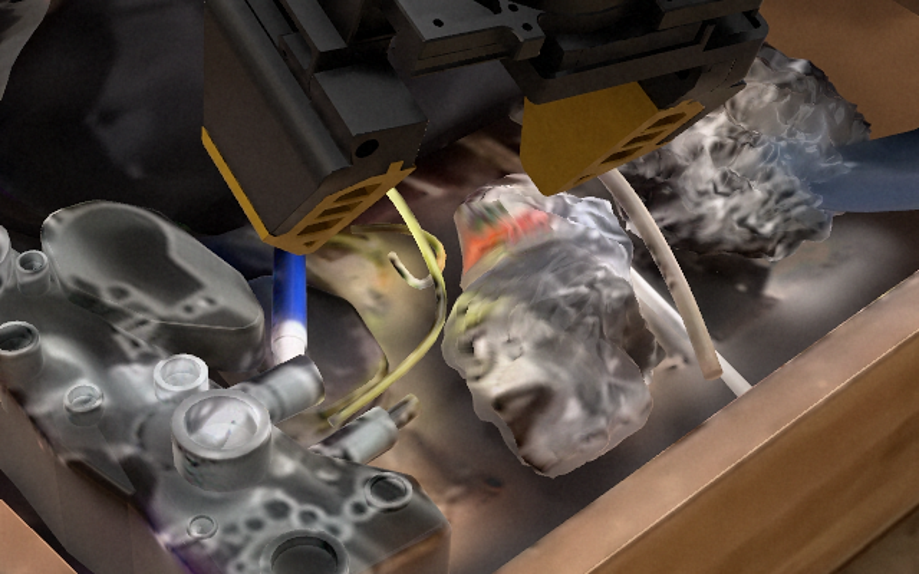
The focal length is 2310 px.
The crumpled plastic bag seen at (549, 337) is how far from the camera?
~28.0 inches
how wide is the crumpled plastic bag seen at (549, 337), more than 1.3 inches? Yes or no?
Yes
